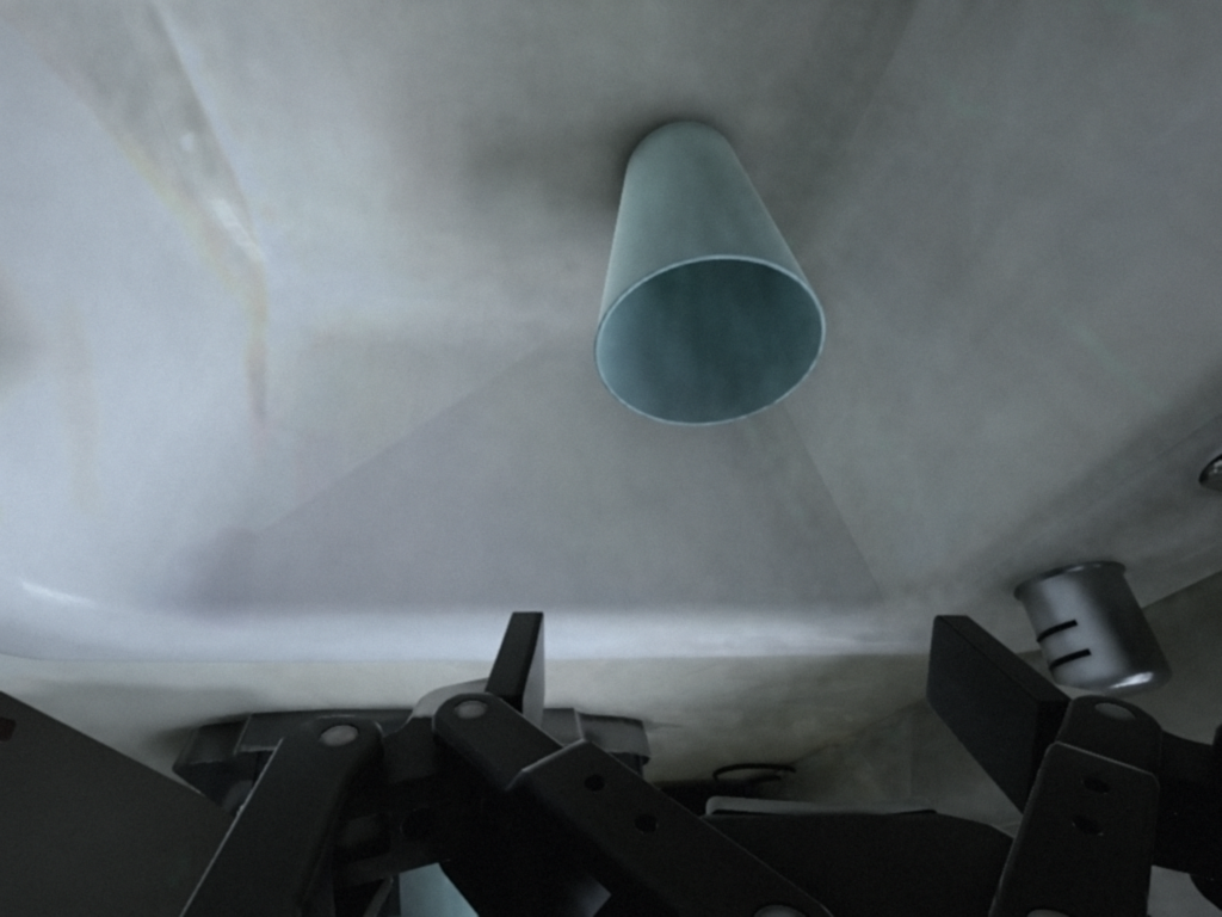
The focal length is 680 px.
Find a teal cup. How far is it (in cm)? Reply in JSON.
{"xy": [707, 277], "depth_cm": 34.1}
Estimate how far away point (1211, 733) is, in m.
0.342
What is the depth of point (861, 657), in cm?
43.5
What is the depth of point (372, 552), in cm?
32.2
